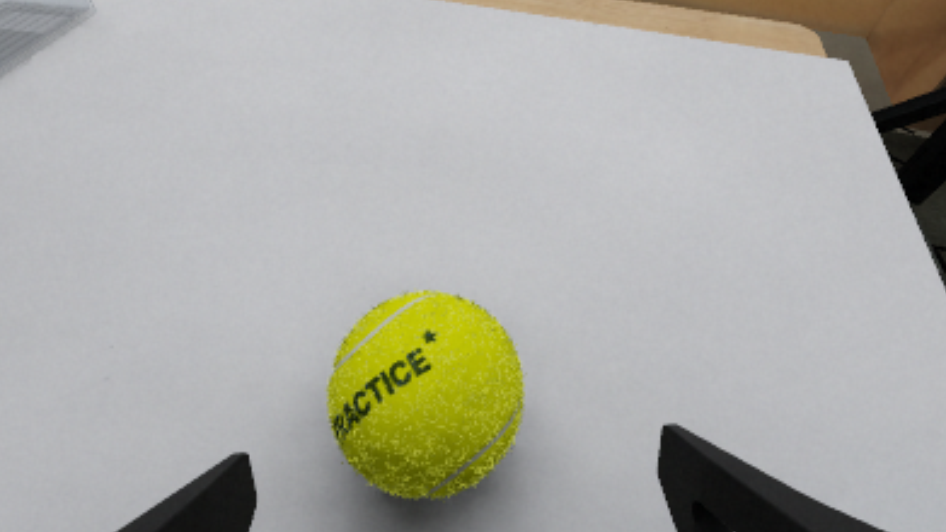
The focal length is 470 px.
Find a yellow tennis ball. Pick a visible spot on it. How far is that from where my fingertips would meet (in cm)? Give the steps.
Where the fingertips would meet: pixel (456, 463), depth ~ 10.3 cm
Yellow tennis ball: pixel (405, 409), depth ~ 13.0 cm
Forward = object depth - fingertip depth = 13.0 - 10.3 = 2.7 cm
Right of the fingertips ~ -1.5 cm
Down from the fingertips ~ -0.1 cm
Straight-line distance = sqrt(forward**2 + right**2 + down**2) = sqrt(2.7**2 + (-1.5)**2 + (-0.1)**2) = 3.1 cm
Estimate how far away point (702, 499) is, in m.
0.085
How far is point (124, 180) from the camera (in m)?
0.274
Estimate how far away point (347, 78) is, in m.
0.346
